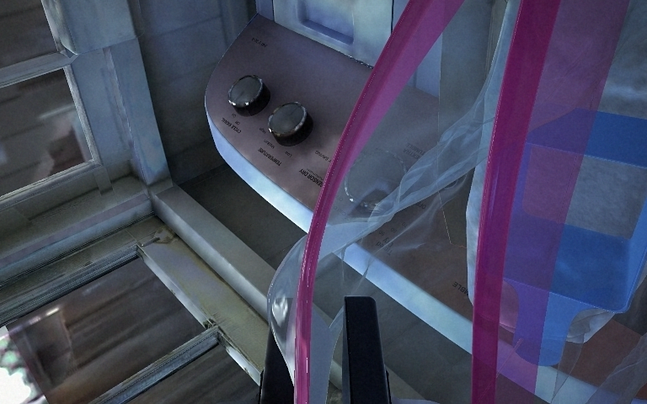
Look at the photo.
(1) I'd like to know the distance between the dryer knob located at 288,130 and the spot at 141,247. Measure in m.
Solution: The dryer knob located at 288,130 and the spot at 141,247 are 0.443 metres apart.
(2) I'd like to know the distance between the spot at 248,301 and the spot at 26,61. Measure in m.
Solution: The spot at 248,301 and the spot at 26,61 are 0.466 metres apart.
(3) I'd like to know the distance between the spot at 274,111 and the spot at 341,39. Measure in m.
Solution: The spot at 274,111 and the spot at 341,39 are 0.130 metres apart.
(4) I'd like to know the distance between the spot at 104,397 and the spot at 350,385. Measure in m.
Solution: The spot at 104,397 and the spot at 350,385 are 0.756 metres apart.
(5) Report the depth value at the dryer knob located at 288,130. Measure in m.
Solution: The dryer knob located at 288,130 has a depth from the camera of 0.684 metres.
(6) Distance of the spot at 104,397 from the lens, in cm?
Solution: The camera is separated from the spot at 104,397 by 76.6 centimetres.
